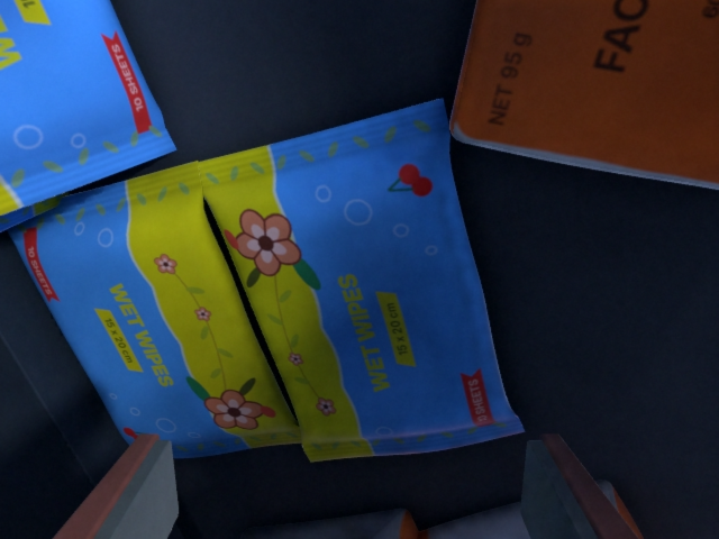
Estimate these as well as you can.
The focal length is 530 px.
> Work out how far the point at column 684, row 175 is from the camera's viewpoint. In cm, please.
12.1 centimetres
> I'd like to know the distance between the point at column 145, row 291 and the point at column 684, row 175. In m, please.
0.172 metres
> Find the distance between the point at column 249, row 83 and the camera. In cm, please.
16.5 centimetres
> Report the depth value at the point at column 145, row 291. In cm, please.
19.4 centimetres
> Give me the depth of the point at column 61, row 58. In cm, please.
14.9 centimetres
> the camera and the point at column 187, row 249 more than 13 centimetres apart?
yes
